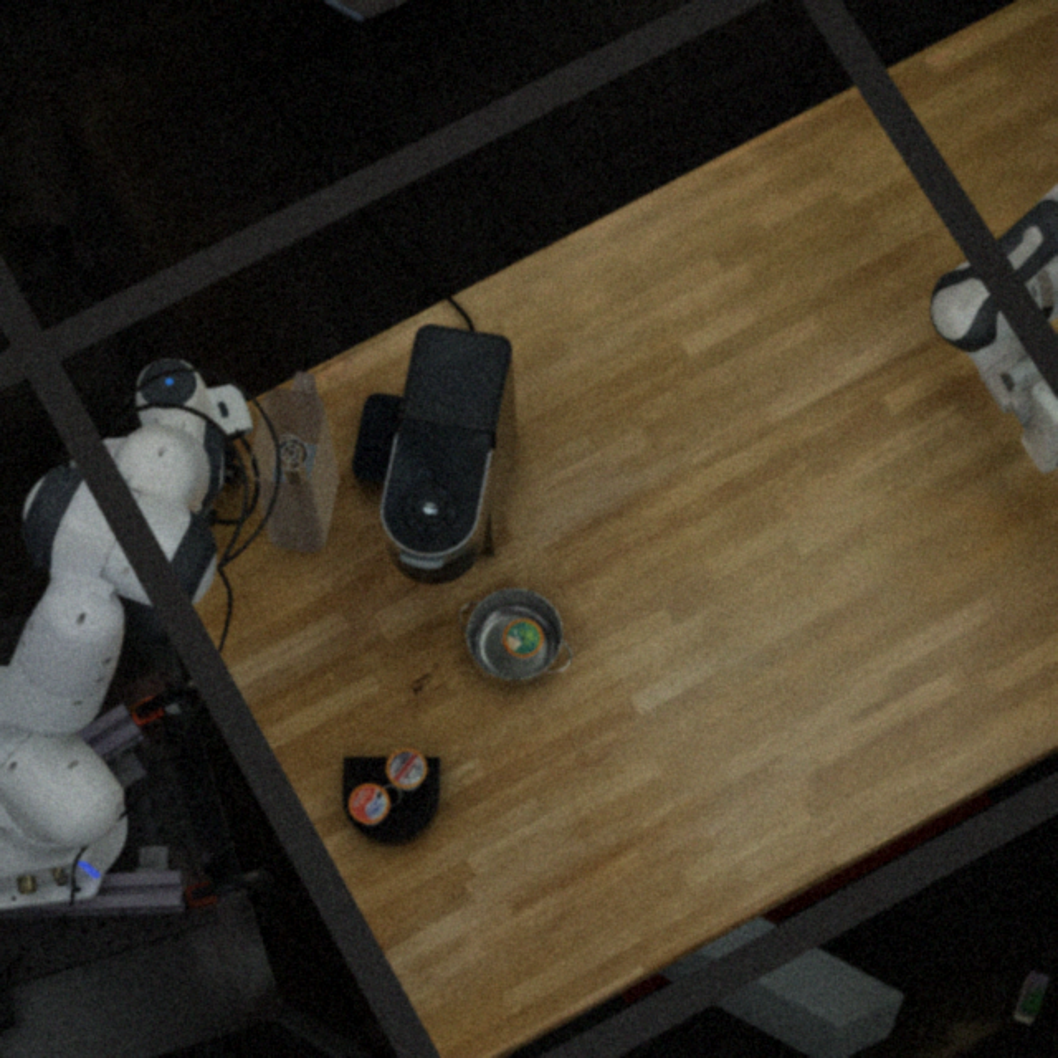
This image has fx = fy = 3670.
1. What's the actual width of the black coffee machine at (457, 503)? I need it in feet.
0.7 feet.
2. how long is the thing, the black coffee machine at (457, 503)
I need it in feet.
1.0 feet.
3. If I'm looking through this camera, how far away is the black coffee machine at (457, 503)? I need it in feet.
14.4 feet.
